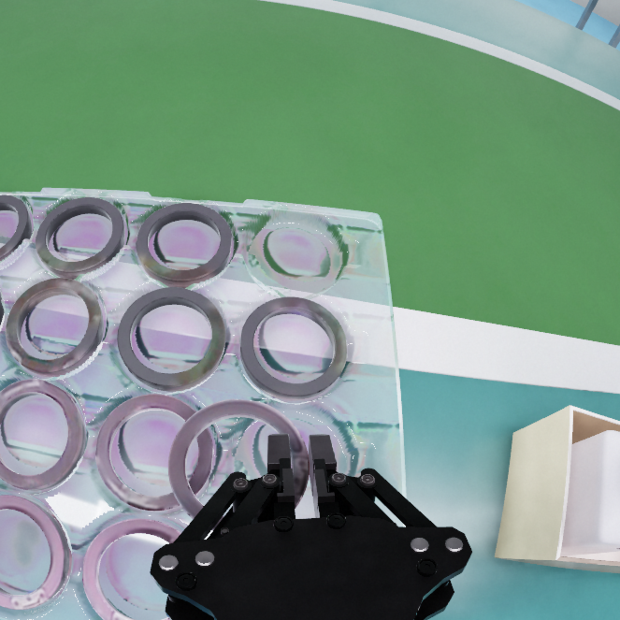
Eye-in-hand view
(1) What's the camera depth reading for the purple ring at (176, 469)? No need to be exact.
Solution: Roughly 6 inches
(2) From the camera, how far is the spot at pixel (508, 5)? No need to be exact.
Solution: Roughly 25 inches
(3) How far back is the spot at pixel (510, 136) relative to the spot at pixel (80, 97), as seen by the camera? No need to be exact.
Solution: Roughly 3 inches
